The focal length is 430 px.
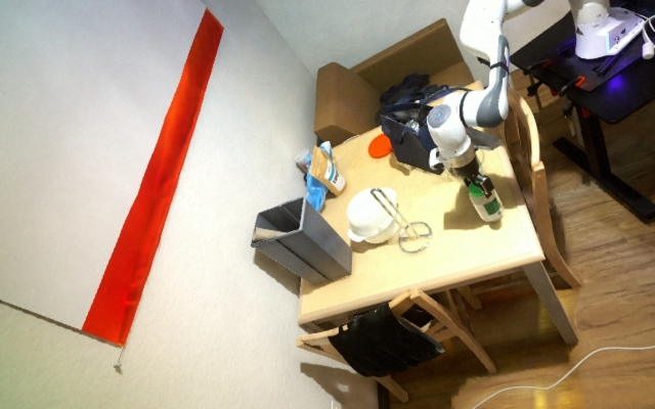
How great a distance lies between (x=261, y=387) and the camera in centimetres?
137.6

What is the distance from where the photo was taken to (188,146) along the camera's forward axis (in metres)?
1.461

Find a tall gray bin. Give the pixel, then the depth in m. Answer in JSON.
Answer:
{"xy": [311, 245], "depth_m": 1.465}

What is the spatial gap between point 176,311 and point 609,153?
215.8cm

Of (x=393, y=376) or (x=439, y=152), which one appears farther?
(x=393, y=376)

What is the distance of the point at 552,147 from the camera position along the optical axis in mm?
2355

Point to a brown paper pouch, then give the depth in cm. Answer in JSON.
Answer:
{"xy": [333, 180], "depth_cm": 185.8}

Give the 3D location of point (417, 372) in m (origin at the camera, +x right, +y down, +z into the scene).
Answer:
(0.437, 0.822, 2.078)

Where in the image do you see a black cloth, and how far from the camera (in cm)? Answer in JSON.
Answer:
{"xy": [381, 352], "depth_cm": 141.7}

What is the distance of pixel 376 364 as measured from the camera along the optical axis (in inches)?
57.81

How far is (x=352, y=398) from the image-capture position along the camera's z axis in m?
1.822

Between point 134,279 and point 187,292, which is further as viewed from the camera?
point 187,292

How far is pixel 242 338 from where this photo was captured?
1.375m

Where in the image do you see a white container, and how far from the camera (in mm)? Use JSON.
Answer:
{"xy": [392, 225], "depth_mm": 1586}

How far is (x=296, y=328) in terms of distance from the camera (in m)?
1.646

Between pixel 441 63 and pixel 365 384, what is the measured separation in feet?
6.070

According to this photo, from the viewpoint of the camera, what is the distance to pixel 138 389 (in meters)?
1.020

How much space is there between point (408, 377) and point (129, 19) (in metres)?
1.930

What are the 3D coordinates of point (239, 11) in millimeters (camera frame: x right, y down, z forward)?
(-444, -979, 2159)

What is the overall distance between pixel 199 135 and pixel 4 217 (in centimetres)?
73.5

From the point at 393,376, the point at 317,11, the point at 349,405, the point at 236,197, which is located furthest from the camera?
the point at 317,11
